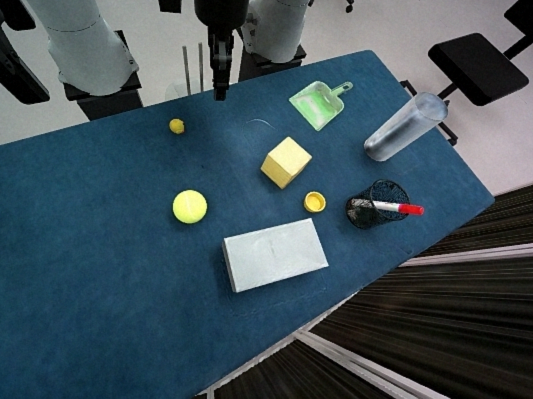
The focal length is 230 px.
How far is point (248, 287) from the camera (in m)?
0.388
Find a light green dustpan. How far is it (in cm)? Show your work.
Location: (312, 104)
Edges: (312, 83), (338, 112)
Apparent span = sqrt((338 - 312)**2 + (112 - 83)**2) = 39 px
Physical span ~ 11.3 cm
Depth = focal length * physical span / apparent span = 230 * 11.3 / 39 = 66.6 cm
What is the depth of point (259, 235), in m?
0.422
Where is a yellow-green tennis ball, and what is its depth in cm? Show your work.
Location: (189, 207)
Edges: (173, 206), (207, 206)
Apparent span = 207 - 173 = 34 px
Physical span ~ 6.4 cm
Depth = focal length * physical span / apparent span = 230 * 6.4 / 34 = 43.3 cm
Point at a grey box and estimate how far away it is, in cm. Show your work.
Location: (274, 263)
Edges: (227, 266), (320, 243)
Apparent span = sqrt((320 - 227)**2 + (266 - 243)**2) = 96 px
Physical span ~ 18.3 cm
Depth = focal length * physical span / apparent span = 230 * 18.3 / 96 = 43.8 cm
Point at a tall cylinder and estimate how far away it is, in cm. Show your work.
Location: (392, 137)
Edges: (396, 114), (413, 139)
Apparent span = sqrt((413 - 396)**2 + (139 - 114)**2) = 30 px
Physical span ~ 7.1 cm
Depth = focal length * physical span / apparent span = 230 * 7.1 / 30 = 54.4 cm
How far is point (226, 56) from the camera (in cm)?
31.7
